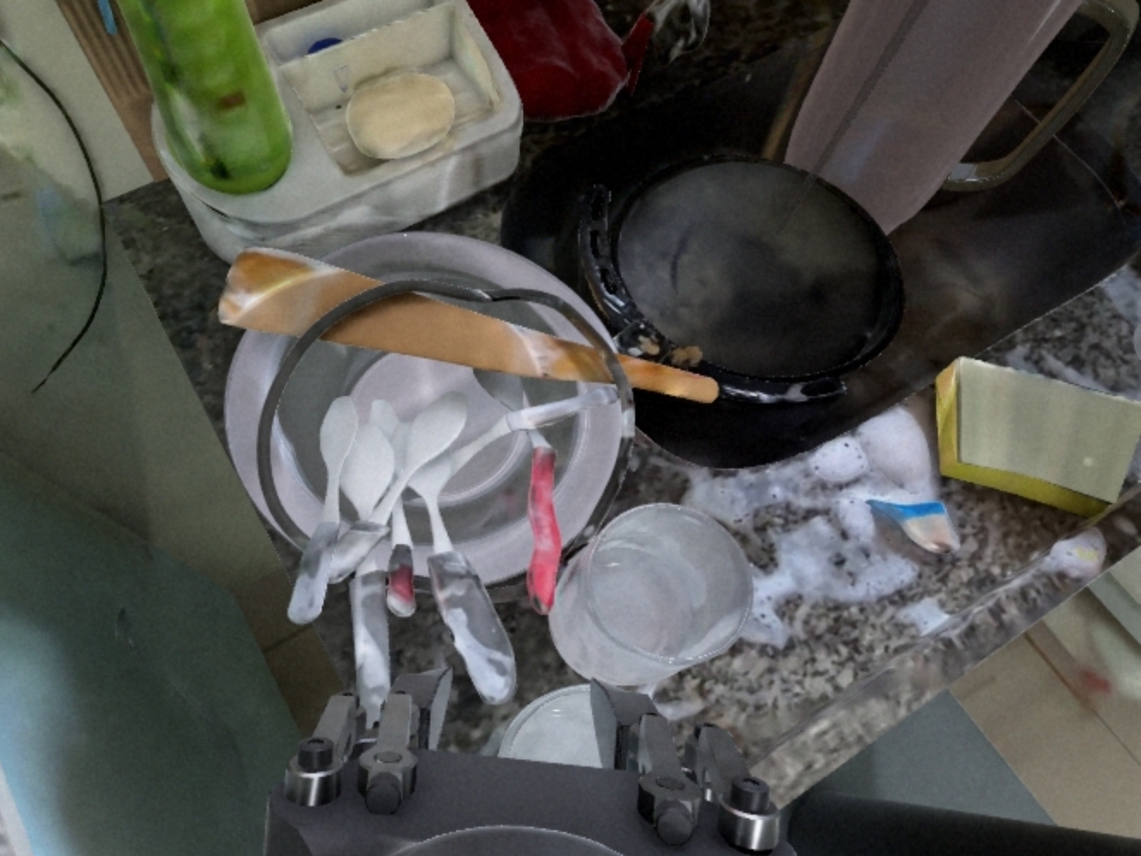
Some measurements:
will need to grip the frosted glass @ (644, 565), how wide is it
[1] 3.7 cm
[2] 6.4 cm
[3] 11.1 cm
[4] 19.1 cm
Answer: 2
What depth does the camera see the cream soap bar @ (415, 119) at?
[1] 197.6 cm
[2] 117.4 cm
[3] 41.5 cm
[4] 69.8 cm
Answer: 3
For the log: distance between the frosted glass @ (644, 565) and the grey handled spoon @ (493, 670)?
[1] 9.7 cm
[2] 14.2 cm
Answer: 1
